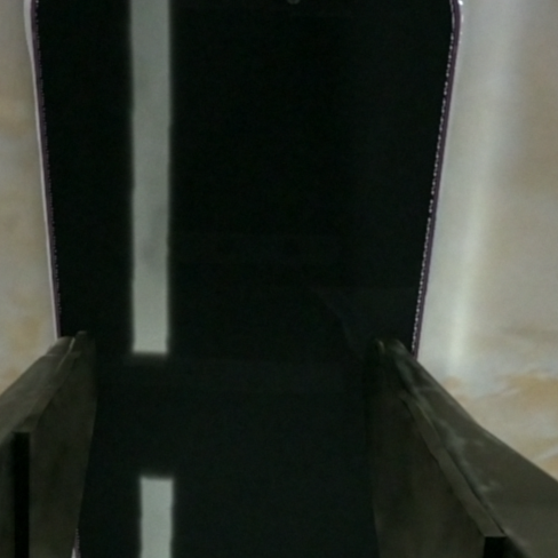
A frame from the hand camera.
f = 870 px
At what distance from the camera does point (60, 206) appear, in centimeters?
16
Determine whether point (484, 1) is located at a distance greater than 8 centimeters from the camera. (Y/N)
Y
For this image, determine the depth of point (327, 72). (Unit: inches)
6
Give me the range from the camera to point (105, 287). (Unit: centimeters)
16
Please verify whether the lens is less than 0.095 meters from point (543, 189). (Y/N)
N
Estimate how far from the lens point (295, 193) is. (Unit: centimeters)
16
